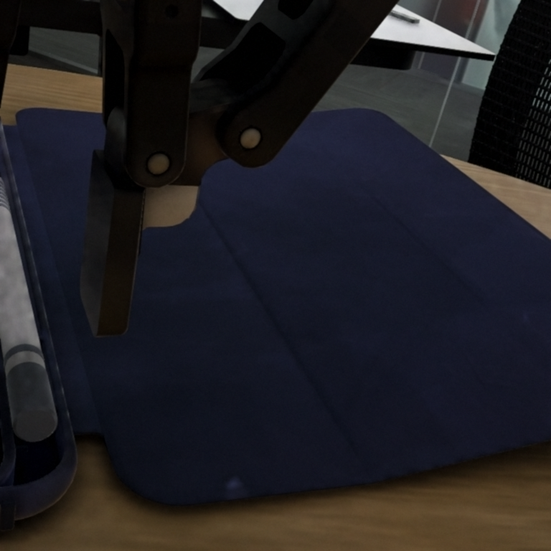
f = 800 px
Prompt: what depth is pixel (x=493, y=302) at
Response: 10.8in

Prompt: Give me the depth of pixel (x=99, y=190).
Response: 6.7in

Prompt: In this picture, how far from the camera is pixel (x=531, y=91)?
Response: 21.5in

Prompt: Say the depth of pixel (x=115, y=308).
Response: 6.8in

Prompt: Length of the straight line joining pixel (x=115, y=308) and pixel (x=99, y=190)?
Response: 1.0in

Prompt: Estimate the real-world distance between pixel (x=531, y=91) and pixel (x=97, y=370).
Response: 16.8in

